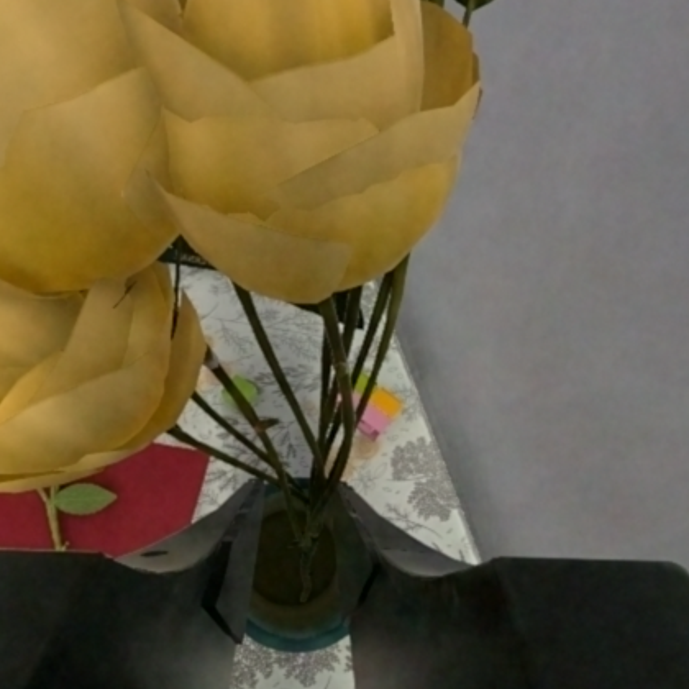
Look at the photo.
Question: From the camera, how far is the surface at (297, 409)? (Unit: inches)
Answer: 4 inches

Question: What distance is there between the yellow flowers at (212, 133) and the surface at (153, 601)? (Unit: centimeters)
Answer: 5 centimeters

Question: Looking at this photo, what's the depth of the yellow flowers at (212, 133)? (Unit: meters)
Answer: 0.04 meters

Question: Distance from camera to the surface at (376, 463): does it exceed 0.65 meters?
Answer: No

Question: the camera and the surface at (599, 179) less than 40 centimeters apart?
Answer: Yes

